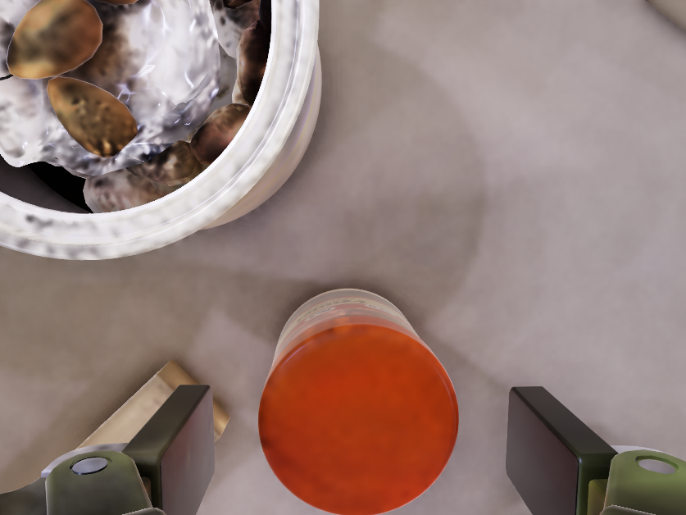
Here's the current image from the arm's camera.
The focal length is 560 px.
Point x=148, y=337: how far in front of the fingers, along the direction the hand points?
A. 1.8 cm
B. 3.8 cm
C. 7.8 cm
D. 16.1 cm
B
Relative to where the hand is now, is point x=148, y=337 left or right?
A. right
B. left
B
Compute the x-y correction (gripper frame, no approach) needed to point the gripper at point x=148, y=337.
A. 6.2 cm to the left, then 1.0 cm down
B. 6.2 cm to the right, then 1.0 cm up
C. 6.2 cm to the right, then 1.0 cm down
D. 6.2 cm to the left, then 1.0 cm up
D
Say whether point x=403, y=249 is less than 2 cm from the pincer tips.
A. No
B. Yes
A
